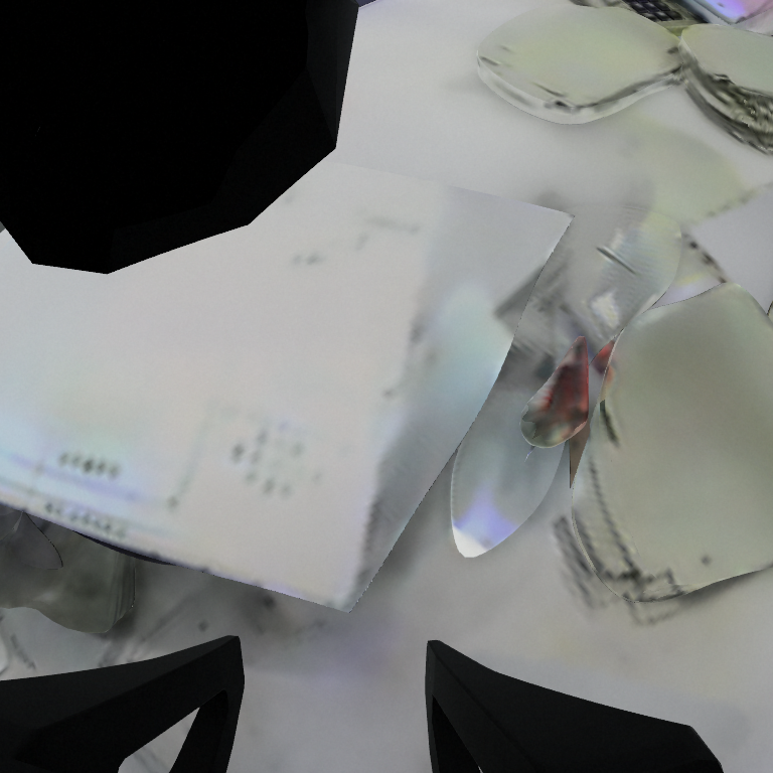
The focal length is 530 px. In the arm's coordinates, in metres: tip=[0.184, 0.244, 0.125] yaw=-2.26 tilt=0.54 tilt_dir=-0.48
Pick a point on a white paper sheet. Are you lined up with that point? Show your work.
White paper sheet: pixel (240, 387)
Going straight down, the gripper lands at: (390, 643)
Offset right in the image ≈ -0.037 m
Offset up in the image ≈ 0.083 m
Image right, in the arm's axes = (cos(yaw), sin(yaw)) = (cos(-2.26), sin(-2.26)) = (-0.636, -0.772)
Image up, in the arm's axes = (-sin(yaw), cos(yaw)) = (0.772, -0.636)
Move = offset right × image right + offset up × image up = -0.037 × (-0.636, -0.772) + 0.083 × (0.772, -0.636) = (0.088, -0.024) m
New position = tip + move = (0.184, 0.244) + (0.088, -0.024) = (0.272, 0.220) m
Length of the move = √(0.088² + (-0.024)²) = 0.091 m
Lined up (within 0.02 m)? 0.091 ≥ 0.02, so no
